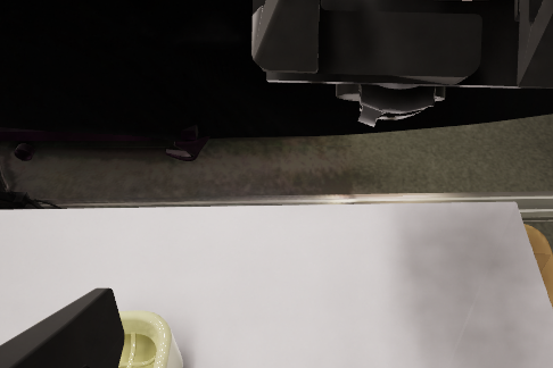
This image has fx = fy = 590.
1. If the gripper were to line up with point (529, 292), would it shift left or right?
[A] left
[B] right
[B] right
2. Question for the scene: gripper goes 4 in ahead in its facing direction — is point (529, 292) still beyond it?
[A] No
[B] Yes
[B] Yes
3. Measure the sideways offset of point (165, 316) from the jaws.
[A] left: 4.6 in
[B] right: 4.6 in
[A] left: 4.6 in
4. what depth is point (165, 316) at
[A] 15.0 in
[B] 7.2 in
[C] 3.5 in
[A] 15.0 in
5. How far do you have to raise or lower the gripper, in its own frame, to point straight at point (165, 316)?
[A] down: 7.5 in
[B] up: 7.5 in
[A] down: 7.5 in
